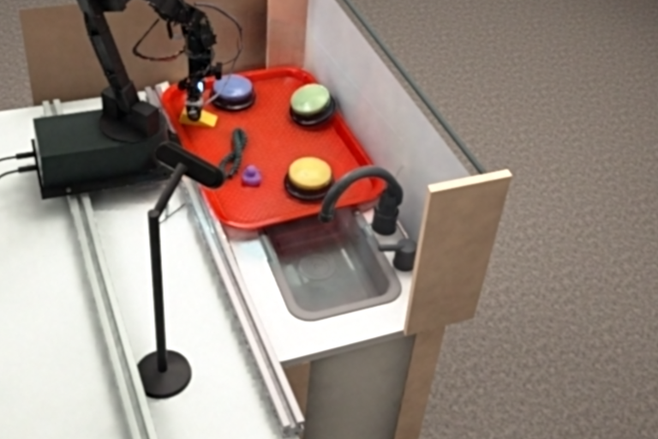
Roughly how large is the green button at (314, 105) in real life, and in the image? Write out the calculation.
True size ≈ 8.4 cm
Endpoints: (290, 105), (335, 105)
Size in the image = 335 − 290 = 45 px
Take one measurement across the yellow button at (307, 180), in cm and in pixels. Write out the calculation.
True size ≈ 8.3 cm
Endpoints: (295, 198), (322, 161)
Size in the image = √((322 − 295)² + (198 − 161)²) = 46 px
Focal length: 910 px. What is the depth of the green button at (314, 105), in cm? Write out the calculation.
Distance = focal length × true size ÷ size in the image = 910 × 8.4 ÷ 45 = 169.9 cm
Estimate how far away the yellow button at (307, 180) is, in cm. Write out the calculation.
Distance = focal length × true size ÷ size in the image = 910 × 8.3 ÷ 46 = 164.2 cm
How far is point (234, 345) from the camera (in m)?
1.324
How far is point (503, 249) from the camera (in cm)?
256.9
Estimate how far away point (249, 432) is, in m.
1.216
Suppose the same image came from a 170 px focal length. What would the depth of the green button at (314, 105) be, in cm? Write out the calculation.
Distance = focal length × true size ÷ size in the image = 170 × 8.4 ÷ 45 = 31.7 cm
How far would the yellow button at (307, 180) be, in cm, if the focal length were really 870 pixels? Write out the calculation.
Distance = focal length × true size ÷ size in the image = 870 × 8.3 ÷ 46 = 157.0 cm
